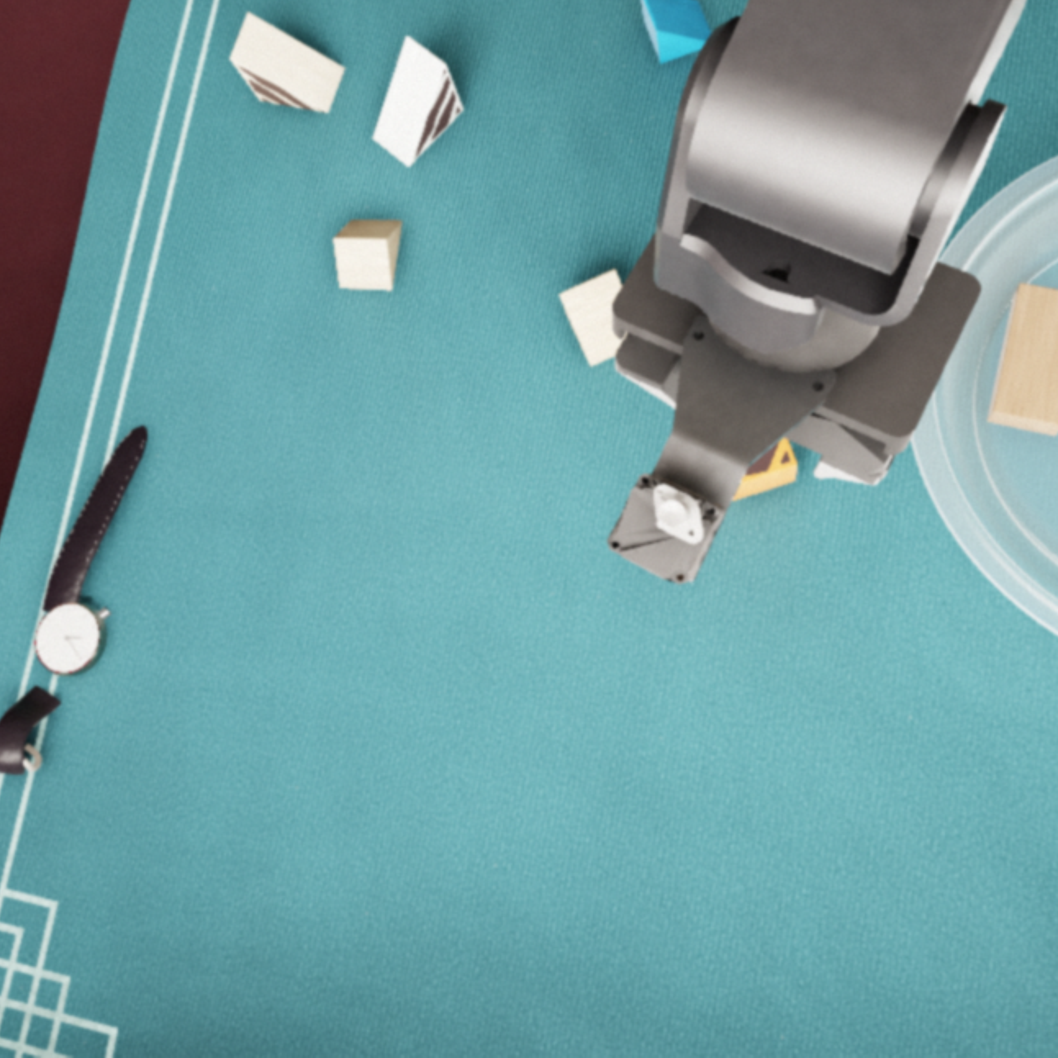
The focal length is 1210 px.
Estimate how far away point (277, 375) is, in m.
0.593
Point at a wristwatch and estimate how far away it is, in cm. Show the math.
Location: (61, 639)
Opposite edges: (63, 676), (105, 465)
Span in pixels = √((105 − 63)² + (676 − 465)²) = 215 px
Actual span ≈ 10.2 cm
Depth = focal length × actual span / span in pixels = 1210 × 10.2 / 215 = 57.4 cm
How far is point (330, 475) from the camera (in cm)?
57.2
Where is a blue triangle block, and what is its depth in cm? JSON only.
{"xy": [683, 28], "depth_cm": 58.6}
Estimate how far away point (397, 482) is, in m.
0.564
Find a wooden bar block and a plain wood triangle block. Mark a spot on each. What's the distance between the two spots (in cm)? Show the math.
Wooden bar block: at (1045, 321), depth ≈ 50.3 cm
Plain wood triangle block: at (377, 243), depth ≈ 58.3 cm
Offset across the image ≈ 28.8 cm
Depth offset = 58.3 − 50.3 = 8.0 cm
Total distance = √(offset across the image² + depth offset²) = √(28.8² + 8.0²) = 29.9 cm
